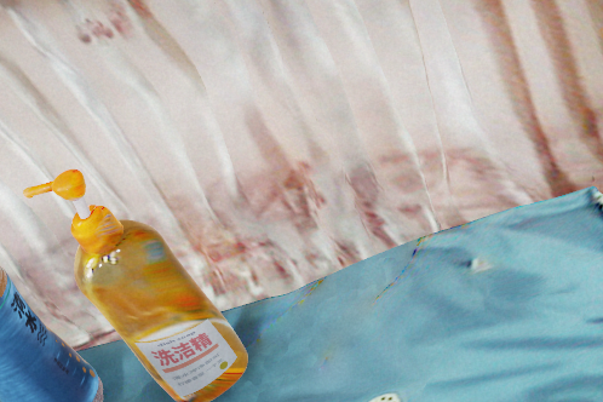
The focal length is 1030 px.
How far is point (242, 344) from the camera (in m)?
1.02
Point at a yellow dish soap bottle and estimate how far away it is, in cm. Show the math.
Location: (139, 260)
Edges: (123, 340), (197, 283)
Size in the image = √((197 − 123)² + (340 − 283)²) = 93 px
Actual size ≈ 8.2 cm
Distance from the camera = focal length × actual size ÷ size in the image = 1030 × 8.2 ÷ 93 = 90.8 cm
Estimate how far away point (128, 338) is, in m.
0.92
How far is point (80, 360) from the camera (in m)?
1.02
